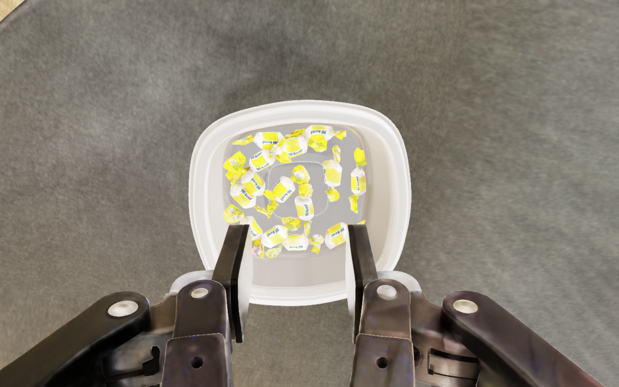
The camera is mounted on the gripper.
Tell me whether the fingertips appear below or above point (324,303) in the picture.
above
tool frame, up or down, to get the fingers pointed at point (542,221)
down
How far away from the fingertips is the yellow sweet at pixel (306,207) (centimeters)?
24.8 cm
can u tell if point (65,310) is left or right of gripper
left
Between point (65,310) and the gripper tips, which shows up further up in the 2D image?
the gripper tips
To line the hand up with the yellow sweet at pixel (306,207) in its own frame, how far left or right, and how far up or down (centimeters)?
0.1 cm to the right, then 9.0 cm down
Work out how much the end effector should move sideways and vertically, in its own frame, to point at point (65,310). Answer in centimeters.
23.4 cm to the left, then 19.6 cm down
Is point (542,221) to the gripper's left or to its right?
right
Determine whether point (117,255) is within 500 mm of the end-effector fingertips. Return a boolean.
true
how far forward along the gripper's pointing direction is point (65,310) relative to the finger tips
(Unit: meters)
0.220 m
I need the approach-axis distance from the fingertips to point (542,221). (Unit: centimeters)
26.5 cm
